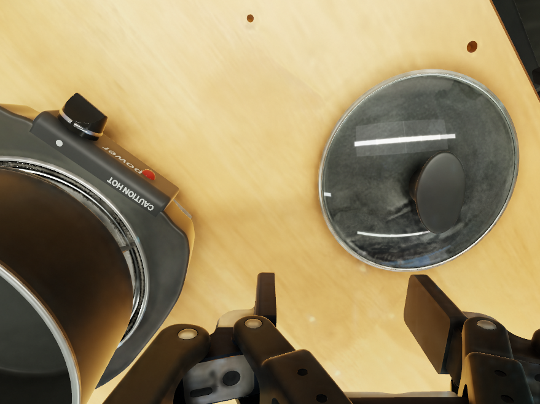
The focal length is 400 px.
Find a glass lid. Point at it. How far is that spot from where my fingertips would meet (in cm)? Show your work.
Where the fingertips would meet: at (339, 288), depth ≈ 16.7 cm
Glass lid: at (427, 136), depth ≈ 30.7 cm
Forward = object depth − fingertip depth = 30.7 − 16.7 = 14.0 cm
Right of the fingertips ≈ 8.8 cm
Down from the fingertips ≈ -10.5 cm
Distance = √(forward² + right² + down²) = √(14.0² + 8.8² + (-10.5)²) = 19.6 cm
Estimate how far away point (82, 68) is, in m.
0.30
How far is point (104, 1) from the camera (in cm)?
28.8
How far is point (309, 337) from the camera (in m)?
0.40
